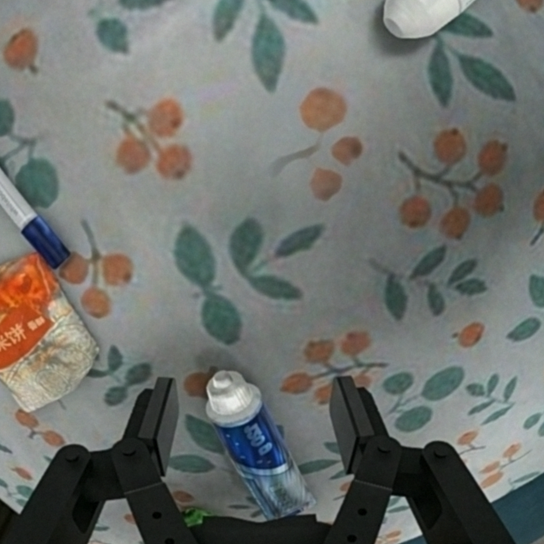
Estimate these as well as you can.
<question>Looking at this wrist-camera photo, should the end effector go up or down to be pointed right at the surface at 36,103?</question>
<answer>Up</answer>
<question>Does the direction the gripper faces take it within 4 centimetres of the surface at 156,321? Return a boolean.</question>
<answer>False</answer>
<question>To get my fingers lined up with the surface at 36,103, which way and how far do I move sideways? Answer in centimeters.</question>
<answer>12.6 centimetres to the left</answer>
